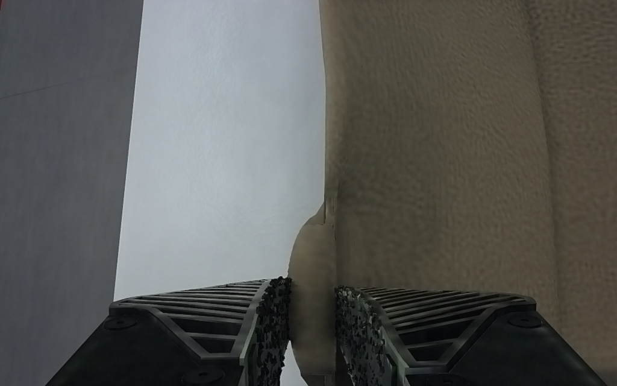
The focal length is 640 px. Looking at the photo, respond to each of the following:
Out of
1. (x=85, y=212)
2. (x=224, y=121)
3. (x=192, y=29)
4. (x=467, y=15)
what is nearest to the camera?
(x=467, y=15)

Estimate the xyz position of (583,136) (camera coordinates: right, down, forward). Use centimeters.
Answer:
(9.6, -2.0, 22.2)

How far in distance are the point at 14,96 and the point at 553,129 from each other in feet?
6.308

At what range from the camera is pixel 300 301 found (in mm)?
136

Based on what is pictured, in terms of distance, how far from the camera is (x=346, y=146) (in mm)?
163

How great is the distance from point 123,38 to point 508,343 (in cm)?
171.8

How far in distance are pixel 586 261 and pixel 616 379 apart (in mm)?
37

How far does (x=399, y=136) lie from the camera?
0.566 feet

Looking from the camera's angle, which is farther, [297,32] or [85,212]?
[85,212]

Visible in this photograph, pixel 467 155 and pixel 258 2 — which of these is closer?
pixel 467 155

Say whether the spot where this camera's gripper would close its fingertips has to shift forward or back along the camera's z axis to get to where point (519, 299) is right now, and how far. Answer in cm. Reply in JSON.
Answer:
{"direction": "back", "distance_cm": 4.4}

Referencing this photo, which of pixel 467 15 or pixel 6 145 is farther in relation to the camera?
pixel 6 145

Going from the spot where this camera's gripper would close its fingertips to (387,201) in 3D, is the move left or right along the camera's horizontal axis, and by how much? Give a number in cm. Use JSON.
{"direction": "right", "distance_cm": 1.9}

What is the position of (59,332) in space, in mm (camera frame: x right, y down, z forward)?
(-613, 343, 1563)

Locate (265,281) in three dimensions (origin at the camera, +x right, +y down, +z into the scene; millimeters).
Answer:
(-8, 17, 122)

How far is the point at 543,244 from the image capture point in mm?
206

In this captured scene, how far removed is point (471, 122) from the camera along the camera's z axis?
0.632ft

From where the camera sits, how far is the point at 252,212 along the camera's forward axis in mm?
339

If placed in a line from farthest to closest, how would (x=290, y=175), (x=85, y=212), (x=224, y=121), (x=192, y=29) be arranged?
(x=85, y=212) > (x=192, y=29) > (x=224, y=121) > (x=290, y=175)

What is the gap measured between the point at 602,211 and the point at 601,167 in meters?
0.015

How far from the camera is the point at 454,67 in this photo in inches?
7.69

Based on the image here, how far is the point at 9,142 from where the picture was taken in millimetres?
1838

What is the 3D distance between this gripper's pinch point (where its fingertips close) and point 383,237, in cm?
2.9

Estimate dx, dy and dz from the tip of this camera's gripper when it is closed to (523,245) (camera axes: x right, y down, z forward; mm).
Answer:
(66, -7, 49)

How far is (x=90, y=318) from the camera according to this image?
1.517m

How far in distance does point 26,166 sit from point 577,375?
6.181 ft

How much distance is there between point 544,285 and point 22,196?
1775 millimetres
